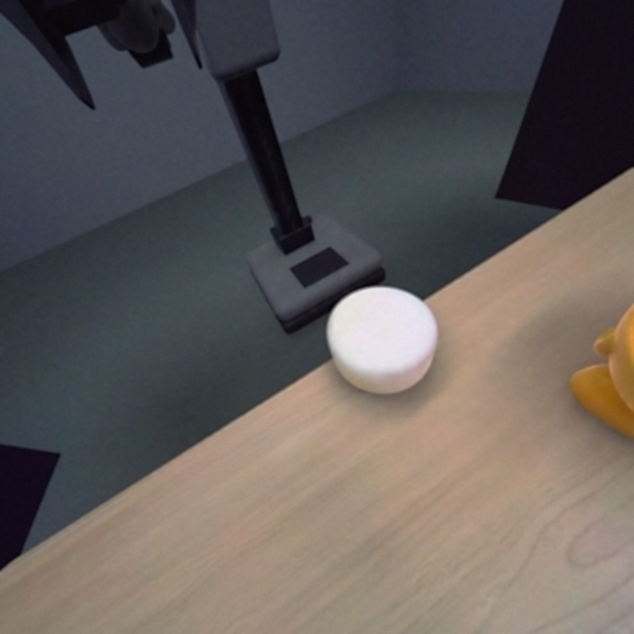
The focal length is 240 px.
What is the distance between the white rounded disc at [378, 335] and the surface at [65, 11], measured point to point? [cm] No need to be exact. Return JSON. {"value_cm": 35}
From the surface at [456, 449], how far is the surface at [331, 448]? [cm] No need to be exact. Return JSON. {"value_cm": 7}
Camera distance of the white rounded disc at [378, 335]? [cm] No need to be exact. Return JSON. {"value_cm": 13}
